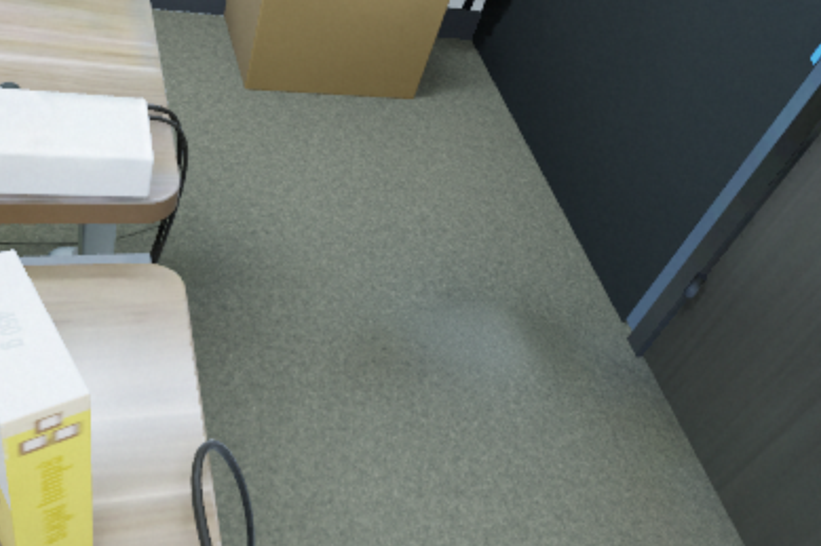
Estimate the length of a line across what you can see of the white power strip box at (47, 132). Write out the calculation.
True size ≈ 7.9 cm
Endpoints: (43, 193), (50, 93)
Size in pixels = √((50 - 43)² + (193 - 93)²) = 100 px
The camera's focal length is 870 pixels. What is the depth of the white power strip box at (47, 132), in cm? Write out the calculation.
Distance = focal length · true size / size in pixels = 870 · 7.9 / 100 = 68.7 cm
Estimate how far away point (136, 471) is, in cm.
58.9
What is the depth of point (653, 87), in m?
1.967
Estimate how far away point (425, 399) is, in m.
1.748
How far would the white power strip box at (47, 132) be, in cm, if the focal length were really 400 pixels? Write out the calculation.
Distance = focal length · true size / size in pixels = 400 · 7.9 / 100 = 31.6 cm
